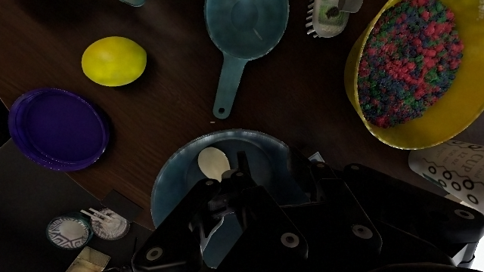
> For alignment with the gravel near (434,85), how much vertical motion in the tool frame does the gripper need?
5.3 centimetres up.
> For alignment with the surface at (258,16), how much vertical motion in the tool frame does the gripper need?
12.7 centimetres up.
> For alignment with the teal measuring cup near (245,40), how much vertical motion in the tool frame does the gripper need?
10.3 centimetres up.
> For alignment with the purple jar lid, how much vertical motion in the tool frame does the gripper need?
0.4 centimetres up.
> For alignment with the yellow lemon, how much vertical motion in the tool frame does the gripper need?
7.4 centimetres up.
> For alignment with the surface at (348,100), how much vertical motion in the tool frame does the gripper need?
3.1 centimetres up.
